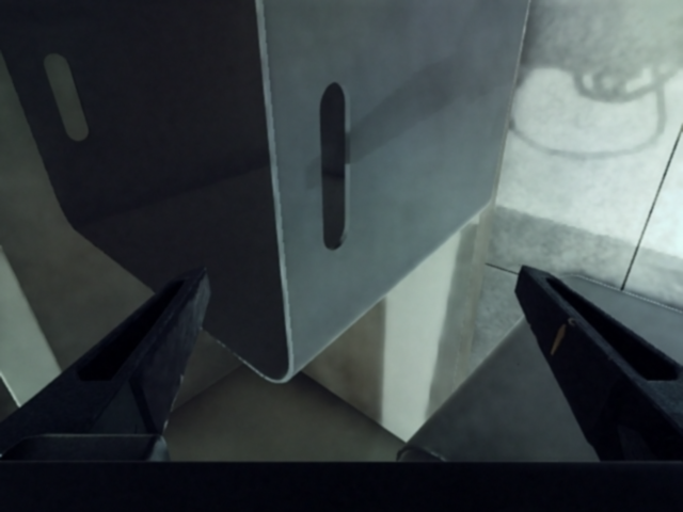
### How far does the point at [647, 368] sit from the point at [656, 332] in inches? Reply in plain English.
They're about 13.0 inches apart.

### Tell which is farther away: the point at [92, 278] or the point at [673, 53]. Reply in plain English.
The point at [92, 278] is further away.

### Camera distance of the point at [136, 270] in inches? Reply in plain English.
The depth is 13.9 inches.

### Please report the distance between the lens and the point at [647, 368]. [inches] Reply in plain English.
3.5 inches, roughly.

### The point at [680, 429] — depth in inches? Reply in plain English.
I'd say 2.6 inches.

